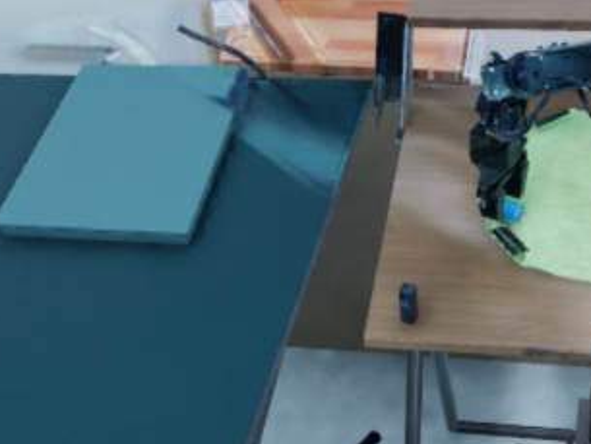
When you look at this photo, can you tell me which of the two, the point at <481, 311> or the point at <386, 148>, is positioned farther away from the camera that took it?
The point at <386, 148>
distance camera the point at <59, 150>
About 1.45 metres
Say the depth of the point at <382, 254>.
About 1.30 metres
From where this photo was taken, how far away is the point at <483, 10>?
About 1.44 metres
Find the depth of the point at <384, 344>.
About 1.20 metres
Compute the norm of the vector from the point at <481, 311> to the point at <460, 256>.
About 0.09 metres
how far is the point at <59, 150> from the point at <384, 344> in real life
About 0.51 metres
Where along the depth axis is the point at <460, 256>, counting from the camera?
About 1.29 metres
